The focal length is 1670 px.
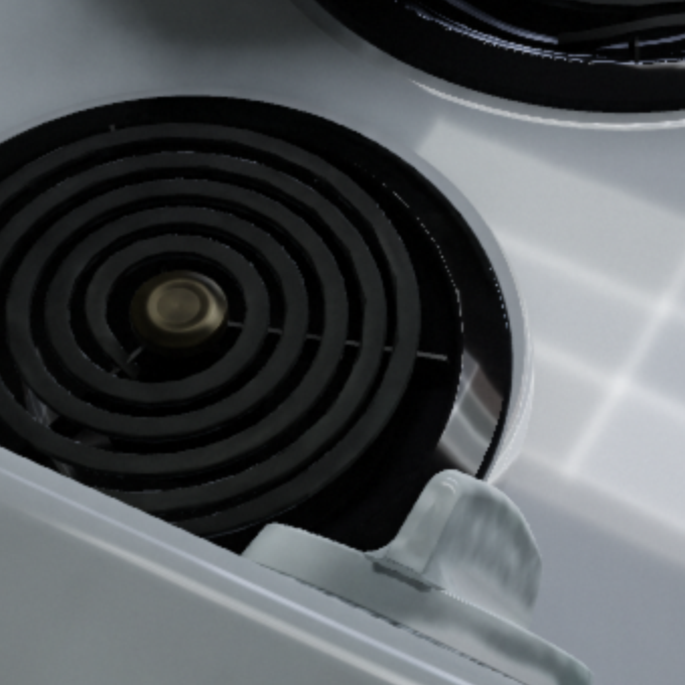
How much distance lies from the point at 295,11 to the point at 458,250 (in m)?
0.12

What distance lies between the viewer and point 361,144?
51.8cm

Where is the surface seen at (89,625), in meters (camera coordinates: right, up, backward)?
(-0.025, -0.028, -0.166)

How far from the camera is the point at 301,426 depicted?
1.653ft

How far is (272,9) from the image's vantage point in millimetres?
560

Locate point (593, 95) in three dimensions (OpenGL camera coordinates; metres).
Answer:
(0.079, 0.078, -0.529)

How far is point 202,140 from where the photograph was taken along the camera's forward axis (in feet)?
1.67

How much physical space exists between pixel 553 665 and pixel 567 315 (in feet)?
0.93

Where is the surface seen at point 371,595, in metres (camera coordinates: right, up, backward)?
(0.004, -0.031, -0.207)

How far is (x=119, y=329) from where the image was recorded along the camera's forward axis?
525 mm

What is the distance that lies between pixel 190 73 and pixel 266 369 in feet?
0.42

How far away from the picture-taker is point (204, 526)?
0.43 metres

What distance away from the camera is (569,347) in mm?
480

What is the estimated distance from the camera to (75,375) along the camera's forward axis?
45.9cm

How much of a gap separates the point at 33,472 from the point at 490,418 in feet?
0.95

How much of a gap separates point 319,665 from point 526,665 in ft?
0.17

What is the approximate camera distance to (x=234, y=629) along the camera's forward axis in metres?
0.17

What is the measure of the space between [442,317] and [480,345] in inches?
0.73
